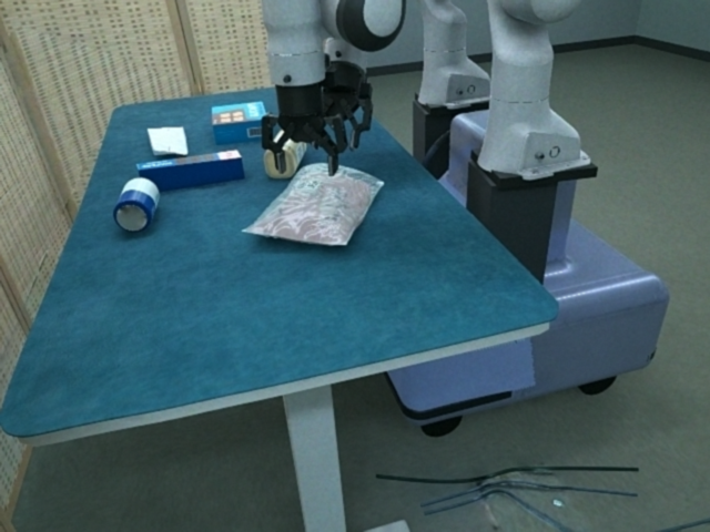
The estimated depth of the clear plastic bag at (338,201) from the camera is 98.6cm.
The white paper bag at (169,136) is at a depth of 141.1cm.
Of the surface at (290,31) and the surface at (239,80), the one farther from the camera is the surface at (239,80).
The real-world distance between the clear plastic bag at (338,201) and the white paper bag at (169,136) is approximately 64.5cm.
